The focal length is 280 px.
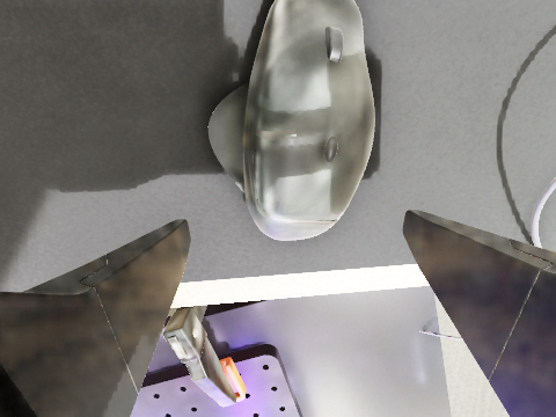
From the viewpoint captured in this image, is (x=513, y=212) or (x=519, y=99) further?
(x=513, y=212)

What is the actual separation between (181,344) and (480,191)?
218 millimetres

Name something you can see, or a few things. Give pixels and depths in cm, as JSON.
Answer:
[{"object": "computer mouse", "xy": [284, 152], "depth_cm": 11.4}]

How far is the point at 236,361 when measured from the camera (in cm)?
23.7

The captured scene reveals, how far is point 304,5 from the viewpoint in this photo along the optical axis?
0.120 meters

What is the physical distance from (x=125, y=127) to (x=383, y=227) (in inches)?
6.57

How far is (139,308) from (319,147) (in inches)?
3.43

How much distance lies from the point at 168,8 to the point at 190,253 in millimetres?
137

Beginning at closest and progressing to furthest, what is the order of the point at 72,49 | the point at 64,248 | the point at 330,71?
the point at 330,71 < the point at 72,49 < the point at 64,248

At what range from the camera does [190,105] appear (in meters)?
0.154

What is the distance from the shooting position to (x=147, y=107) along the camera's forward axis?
0.503ft

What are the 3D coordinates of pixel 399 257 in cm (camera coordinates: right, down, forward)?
(8.0, 3.3, 18.7)

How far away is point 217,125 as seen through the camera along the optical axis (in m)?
0.144

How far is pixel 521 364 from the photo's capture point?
66 mm

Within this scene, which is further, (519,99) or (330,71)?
(519,99)

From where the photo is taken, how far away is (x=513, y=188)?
6.87 inches

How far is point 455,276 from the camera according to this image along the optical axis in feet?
0.277

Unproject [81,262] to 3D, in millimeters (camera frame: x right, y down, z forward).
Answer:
(-130, 36, 180)
